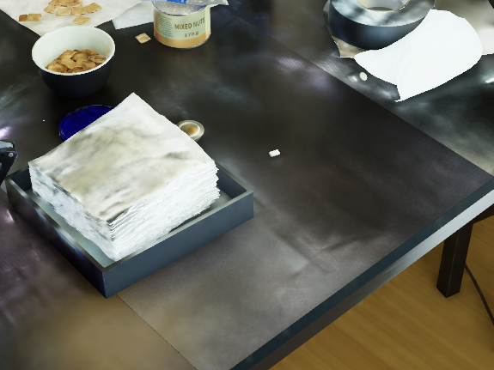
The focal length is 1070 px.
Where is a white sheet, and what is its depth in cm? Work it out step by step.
Position in the image: (423, 59)
Endpoints: (382, 79), (471, 26)
Span in the image = sqrt((471 - 382)^2 + (79 - 26)^2) = 104 px
True span: about 14.8 cm
Distance from the camera = focal length * true span / span in the image = 1070 * 14.8 / 104 = 152.3 cm
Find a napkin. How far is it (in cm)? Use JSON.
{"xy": [108, 183], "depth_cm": 124.3}
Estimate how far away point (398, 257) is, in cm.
129.6
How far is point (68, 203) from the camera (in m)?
1.257
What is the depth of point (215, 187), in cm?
129.8
